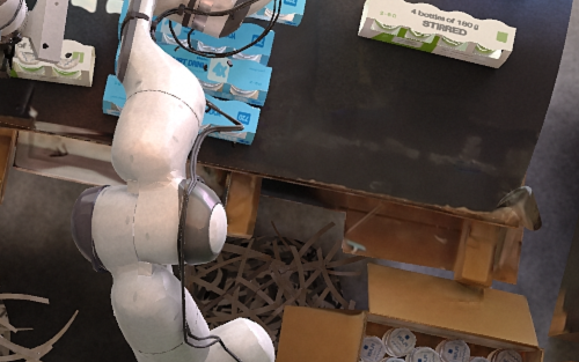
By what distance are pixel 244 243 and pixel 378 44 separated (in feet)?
2.65

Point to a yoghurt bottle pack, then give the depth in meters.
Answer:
[389,23], 2.579 meters

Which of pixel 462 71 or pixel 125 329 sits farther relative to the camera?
pixel 462 71

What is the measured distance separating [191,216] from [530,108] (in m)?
0.96

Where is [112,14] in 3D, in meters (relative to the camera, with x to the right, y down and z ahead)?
(-0.320, -0.302, 2.636)

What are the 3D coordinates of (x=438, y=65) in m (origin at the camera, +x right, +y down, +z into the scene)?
(0.276, -0.215, 2.681)

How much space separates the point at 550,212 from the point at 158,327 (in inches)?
66.45

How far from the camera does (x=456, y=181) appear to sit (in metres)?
2.65

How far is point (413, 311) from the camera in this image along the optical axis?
2633 millimetres

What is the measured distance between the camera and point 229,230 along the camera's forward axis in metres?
2.65

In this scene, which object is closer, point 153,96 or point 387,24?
point 153,96

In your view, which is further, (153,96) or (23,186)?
(23,186)

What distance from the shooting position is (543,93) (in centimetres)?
269.3

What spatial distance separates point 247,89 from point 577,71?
125.9cm

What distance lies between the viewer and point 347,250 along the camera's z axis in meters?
2.75

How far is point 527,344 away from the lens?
2622mm

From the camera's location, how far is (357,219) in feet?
9.05

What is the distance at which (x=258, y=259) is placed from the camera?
10.830 feet
